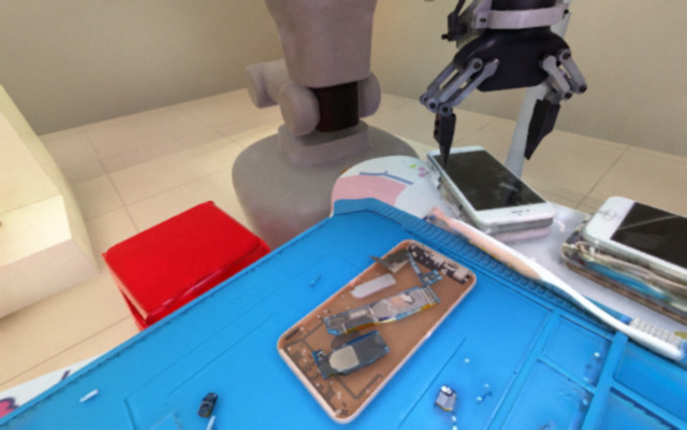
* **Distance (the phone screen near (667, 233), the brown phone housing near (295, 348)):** 11.2 in
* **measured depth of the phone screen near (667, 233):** 8.8 in
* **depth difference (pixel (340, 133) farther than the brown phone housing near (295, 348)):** 24.1 in
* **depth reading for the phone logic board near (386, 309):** 9.1 in
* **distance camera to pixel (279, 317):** 9.5 in
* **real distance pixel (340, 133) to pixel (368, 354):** 27.6 in
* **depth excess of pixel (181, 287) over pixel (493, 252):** 9.4 in
